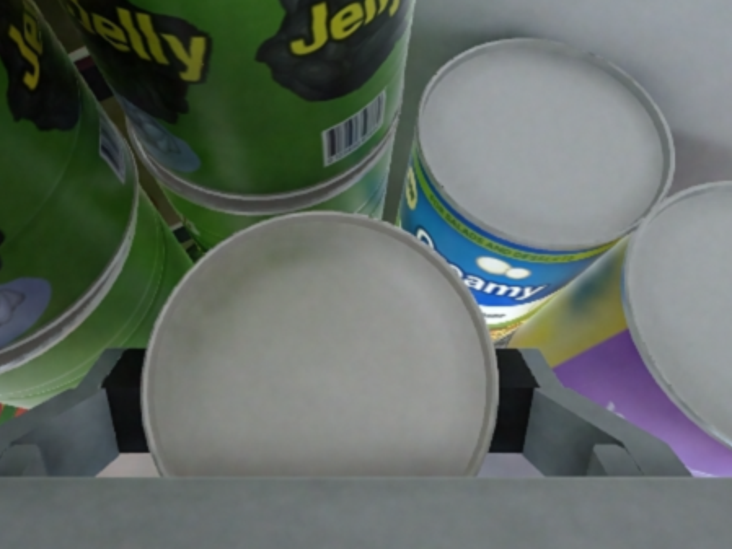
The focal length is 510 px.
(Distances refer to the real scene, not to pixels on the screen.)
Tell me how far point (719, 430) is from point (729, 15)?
106 mm

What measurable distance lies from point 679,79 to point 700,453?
0.107 m

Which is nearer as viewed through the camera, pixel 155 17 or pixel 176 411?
pixel 155 17

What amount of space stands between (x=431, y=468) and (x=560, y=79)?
0.409 ft

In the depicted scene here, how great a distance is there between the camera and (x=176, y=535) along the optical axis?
66 millimetres

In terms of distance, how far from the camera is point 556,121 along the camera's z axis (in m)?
0.155

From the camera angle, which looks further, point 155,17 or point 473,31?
point 473,31

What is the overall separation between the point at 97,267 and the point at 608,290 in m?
0.133

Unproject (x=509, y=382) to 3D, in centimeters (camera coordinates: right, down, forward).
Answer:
(3.0, 2.2, 11.1)

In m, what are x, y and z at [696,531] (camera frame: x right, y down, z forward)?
(0.041, 0.032, 0.069)

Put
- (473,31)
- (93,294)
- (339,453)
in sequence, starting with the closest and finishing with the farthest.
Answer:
1. (339,453)
2. (93,294)
3. (473,31)

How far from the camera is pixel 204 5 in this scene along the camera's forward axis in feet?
0.263

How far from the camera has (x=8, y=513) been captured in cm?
6.7

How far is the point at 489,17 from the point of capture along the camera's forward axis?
16.7 cm

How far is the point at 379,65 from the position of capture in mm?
115

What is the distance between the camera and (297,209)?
0.462ft

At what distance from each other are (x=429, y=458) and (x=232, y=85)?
0.084m

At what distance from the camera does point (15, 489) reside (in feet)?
0.234

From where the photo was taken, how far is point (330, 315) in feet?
0.378

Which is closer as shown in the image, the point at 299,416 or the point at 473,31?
the point at 299,416

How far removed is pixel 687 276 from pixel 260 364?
0.359ft

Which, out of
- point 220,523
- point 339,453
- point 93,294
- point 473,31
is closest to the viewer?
point 220,523

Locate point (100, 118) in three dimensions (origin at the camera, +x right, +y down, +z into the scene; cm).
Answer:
(-6.6, -3.9, 12.1)
